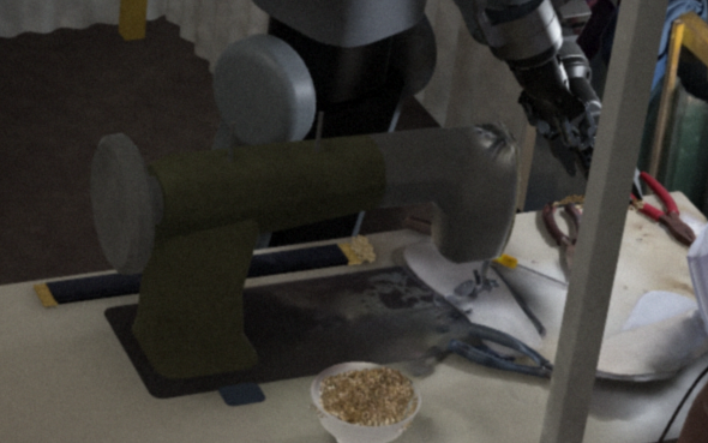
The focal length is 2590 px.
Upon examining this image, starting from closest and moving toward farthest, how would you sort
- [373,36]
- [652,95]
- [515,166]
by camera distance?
[515,166] < [373,36] < [652,95]

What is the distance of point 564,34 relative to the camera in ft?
10.099

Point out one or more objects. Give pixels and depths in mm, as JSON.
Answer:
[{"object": "red handled pliers", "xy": [687, 237], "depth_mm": 3135}, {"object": "sewing machine", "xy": [250, 189], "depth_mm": 2725}, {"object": "dark belt", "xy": [304, 259], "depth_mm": 3008}]

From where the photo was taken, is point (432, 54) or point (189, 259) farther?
point (432, 54)

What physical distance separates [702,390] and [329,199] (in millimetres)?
458

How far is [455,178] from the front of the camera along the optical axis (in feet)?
9.272

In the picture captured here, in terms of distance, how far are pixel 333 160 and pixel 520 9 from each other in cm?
26.6

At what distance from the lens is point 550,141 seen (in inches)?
115.94

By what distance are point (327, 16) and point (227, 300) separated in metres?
0.420

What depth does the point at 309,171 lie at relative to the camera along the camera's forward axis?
2.753 m

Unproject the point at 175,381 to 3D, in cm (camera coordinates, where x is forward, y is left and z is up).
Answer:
(278.7, 19.2, -17.2)

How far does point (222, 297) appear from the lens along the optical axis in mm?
2776

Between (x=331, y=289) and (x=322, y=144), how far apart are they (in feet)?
0.801

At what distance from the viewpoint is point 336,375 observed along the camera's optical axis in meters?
2.746

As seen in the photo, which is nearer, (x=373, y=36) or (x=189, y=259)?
(x=189, y=259)

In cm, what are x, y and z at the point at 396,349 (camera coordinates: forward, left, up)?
(288.3, -4.7, -14.3)

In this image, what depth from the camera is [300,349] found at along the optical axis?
2.863 m

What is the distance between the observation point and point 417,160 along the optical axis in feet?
9.198
